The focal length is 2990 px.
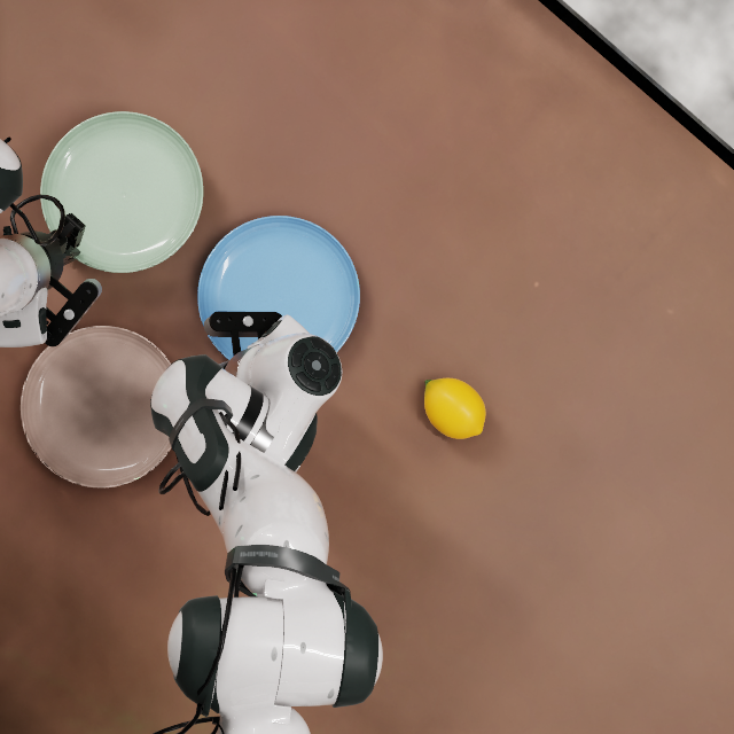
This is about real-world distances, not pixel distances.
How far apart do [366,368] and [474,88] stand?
377mm

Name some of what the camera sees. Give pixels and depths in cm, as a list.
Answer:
- yellow lemon [446, 414]: 363.5 cm
- green plate [131, 216]: 368.7 cm

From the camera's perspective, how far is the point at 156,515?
12.099 feet

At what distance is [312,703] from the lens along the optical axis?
305.1cm

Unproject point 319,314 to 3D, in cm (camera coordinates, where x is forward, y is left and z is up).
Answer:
(370.6, 5.9, 6.5)

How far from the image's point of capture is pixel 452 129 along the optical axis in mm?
3733

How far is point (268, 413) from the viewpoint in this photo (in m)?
3.36

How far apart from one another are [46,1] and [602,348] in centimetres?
82.2

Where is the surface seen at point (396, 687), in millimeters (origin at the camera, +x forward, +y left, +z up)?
(3661, -36, -393)

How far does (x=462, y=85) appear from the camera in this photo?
3738 mm

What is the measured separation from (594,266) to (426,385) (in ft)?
0.85

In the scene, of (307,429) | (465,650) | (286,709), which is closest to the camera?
(286,709)

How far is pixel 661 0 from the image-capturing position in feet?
12.31

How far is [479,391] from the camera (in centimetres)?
369.8

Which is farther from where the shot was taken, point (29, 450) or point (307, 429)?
point (29, 450)

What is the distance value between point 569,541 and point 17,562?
68.0cm

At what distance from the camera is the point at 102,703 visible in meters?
3.67

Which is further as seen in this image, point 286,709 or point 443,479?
point 443,479
